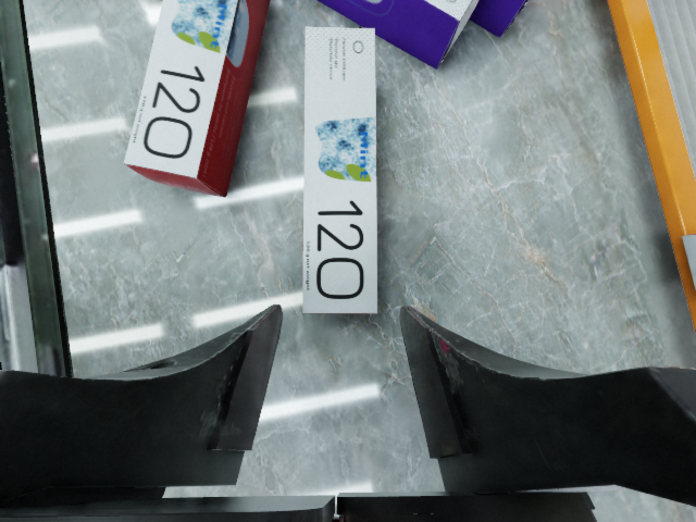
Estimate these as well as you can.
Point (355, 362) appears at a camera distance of 0.186 m.
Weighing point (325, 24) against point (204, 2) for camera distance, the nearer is point (204, 2).
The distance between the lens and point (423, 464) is 0.183 m.
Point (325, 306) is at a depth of 0.148 m.
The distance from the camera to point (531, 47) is 0.204 m.
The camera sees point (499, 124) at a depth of 0.199 m.
